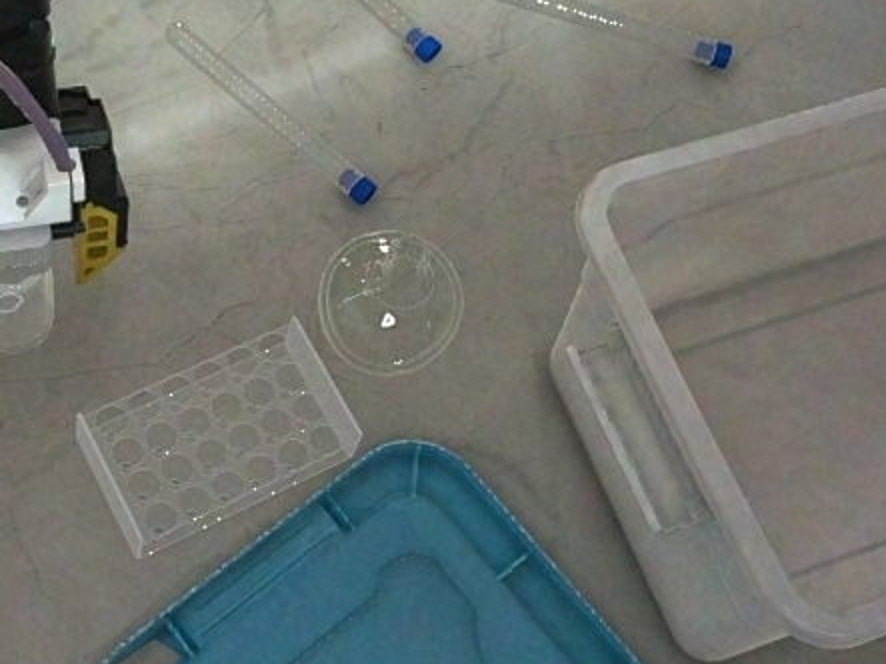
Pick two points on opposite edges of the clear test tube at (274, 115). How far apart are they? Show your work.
True span ~ 14.9 cm
Endpoints: (168, 26), (354, 183)
Apparent span = sqrt((354 - 168)**2 + (183 - 26)**2) = 243 px
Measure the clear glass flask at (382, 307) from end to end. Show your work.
True span ~ 7.8 cm
Endpoints: (337, 353), (439, 251)
Apparent span = sqrt((439 - 337)**2 + (353 - 251)**2) = 144 px
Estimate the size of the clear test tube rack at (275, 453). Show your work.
True span ~ 13.5 cm
Endpoints: (102, 489), (331, 379)
Apparent span = sqrt((331 - 102)**2 + (489 - 379)**2) = 254 px
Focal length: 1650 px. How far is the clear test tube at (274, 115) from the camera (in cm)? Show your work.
Depth = focal length * true span / apparent span = 1650 * 14.9 / 243 = 101.2 cm
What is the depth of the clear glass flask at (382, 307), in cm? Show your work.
Depth = focal length * true span / apparent span = 1650 * 7.8 / 144 = 89.4 cm
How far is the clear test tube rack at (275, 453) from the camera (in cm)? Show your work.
Depth = focal length * true span / apparent span = 1650 * 13.5 / 254 = 87.7 cm
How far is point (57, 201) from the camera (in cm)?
73.8
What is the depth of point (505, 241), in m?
0.961
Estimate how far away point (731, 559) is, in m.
0.753
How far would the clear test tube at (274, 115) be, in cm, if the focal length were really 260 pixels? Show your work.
Depth = focal length * true span / apparent span = 260 * 14.9 / 243 = 15.9 cm
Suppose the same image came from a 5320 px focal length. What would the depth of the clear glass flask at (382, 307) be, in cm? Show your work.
Depth = focal length * true span / apparent span = 5320 * 7.8 / 144 = 288.2 cm
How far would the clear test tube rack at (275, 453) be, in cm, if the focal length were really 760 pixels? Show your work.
Depth = focal length * true span / apparent span = 760 * 13.5 / 254 = 40.4 cm
